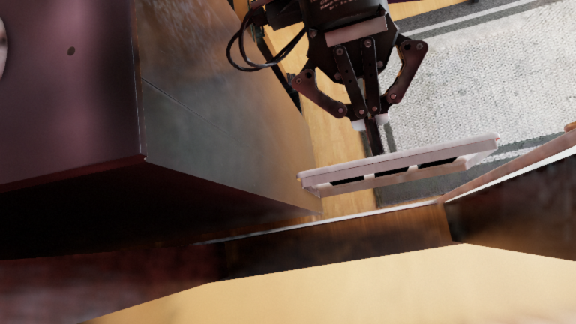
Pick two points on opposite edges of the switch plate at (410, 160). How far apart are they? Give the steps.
True size ≈ 16.4 cm
Opposite edges: (302, 187), (497, 147)
Size in pixels = sqrt((497 - 302)^2 + (187 - 147)^2) = 199 px
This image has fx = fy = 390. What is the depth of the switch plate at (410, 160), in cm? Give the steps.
Depth = focal length * true size / size in pixels = 390 * 16.4 / 199 = 32.1 cm
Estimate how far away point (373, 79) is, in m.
0.346
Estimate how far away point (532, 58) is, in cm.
147.4
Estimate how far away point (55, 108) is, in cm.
32.9
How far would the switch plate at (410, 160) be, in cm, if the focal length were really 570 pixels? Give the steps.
Depth = focal length * true size / size in pixels = 570 * 16.4 / 199 = 47.0 cm
